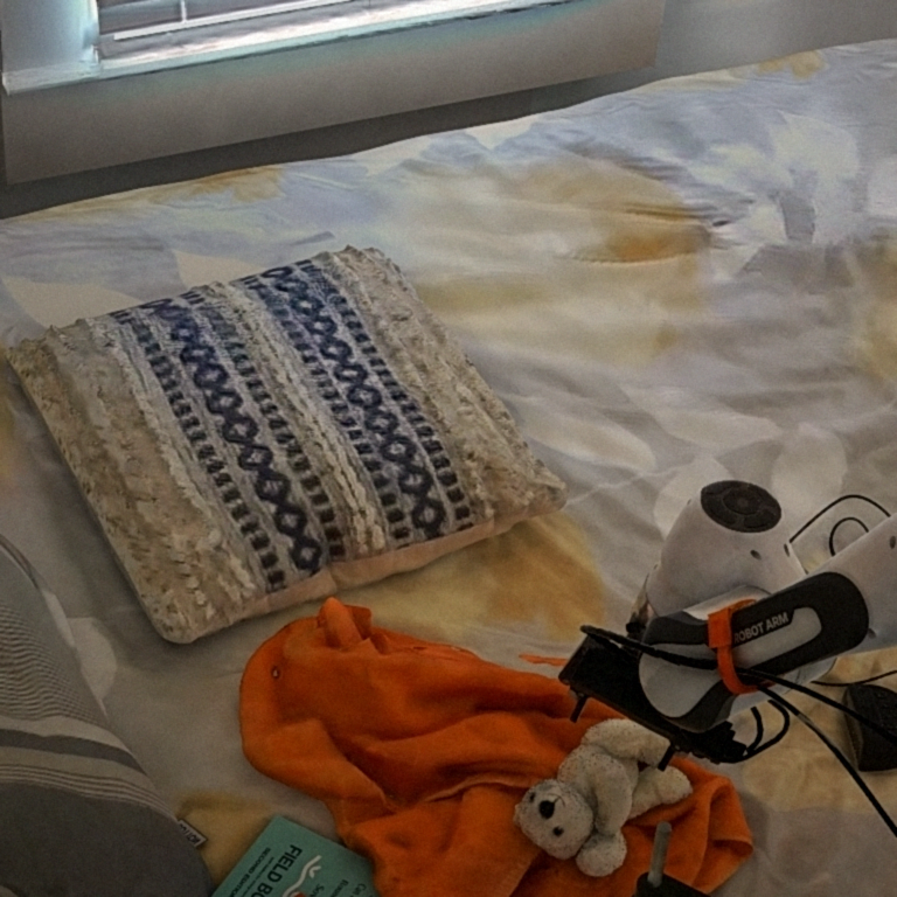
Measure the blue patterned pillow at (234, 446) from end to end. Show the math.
Physical size ≈ 46.9 cm
Endpoints: (82, 497), (474, 366)
Size in pixels = √((474 - 82)² + (497 - 366)²) = 413 px
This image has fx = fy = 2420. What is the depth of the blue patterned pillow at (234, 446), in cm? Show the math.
Distance = focal length × physical size / size in pixels = 2420 × 46.9 / 413 = 274.8 cm
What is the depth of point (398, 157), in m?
3.20
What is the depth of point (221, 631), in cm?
253.9
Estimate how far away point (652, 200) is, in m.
3.15
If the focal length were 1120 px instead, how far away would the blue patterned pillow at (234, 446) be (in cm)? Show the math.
Distance = focal length × physical size / size in pixels = 1120 × 46.9 / 413 = 127.2 cm
